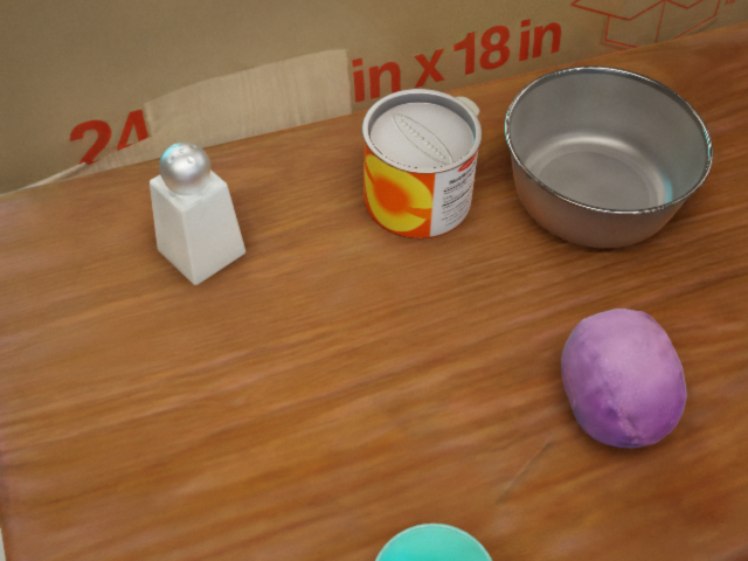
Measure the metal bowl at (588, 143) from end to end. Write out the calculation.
Real span ≈ 11.6 cm
Opposite edges: (511, 156), (712, 156)
Span in pixels = 712 − 511 = 201 px
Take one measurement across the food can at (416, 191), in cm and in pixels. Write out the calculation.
Real span ≈ 6.2 cm
Opposite edges: (363, 188), (472, 196)
Span in pixels = √((472 − 363)² + (196 − 188)²) = 109 px
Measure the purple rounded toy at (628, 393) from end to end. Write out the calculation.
Real span ≈ 6.7 cm
Opposite edges: (599, 313), (647, 445)
Span in pixels = √((647 − 599)² + (445 − 313)²) = 140 px
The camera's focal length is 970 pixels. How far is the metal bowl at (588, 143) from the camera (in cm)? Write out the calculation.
Distance = focal length × real span ÷ span in pixels = 970 × 11.6 ÷ 201 = 56.0 cm
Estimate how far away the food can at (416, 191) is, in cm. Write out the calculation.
Distance = focal length × real span ÷ span in pixels = 970 × 6.2 ÷ 109 = 55.2 cm
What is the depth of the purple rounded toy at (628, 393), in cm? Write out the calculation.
Distance = focal length × real span ÷ span in pixels = 970 × 6.7 ÷ 140 = 46.4 cm
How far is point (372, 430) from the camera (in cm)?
48.4
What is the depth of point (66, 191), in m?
0.564
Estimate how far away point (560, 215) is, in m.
0.539
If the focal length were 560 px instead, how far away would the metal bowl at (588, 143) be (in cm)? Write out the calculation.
Distance = focal length × real span ÷ span in pixels = 560 × 11.6 ÷ 201 = 32.3 cm
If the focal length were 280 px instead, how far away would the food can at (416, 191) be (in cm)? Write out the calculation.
Distance = focal length × real span ÷ span in pixels = 280 × 6.2 ÷ 109 = 15.9 cm
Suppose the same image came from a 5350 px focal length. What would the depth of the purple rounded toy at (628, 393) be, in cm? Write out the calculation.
Distance = focal length × real span ÷ span in pixels = 5350 × 6.7 ÷ 140 = 256.0 cm
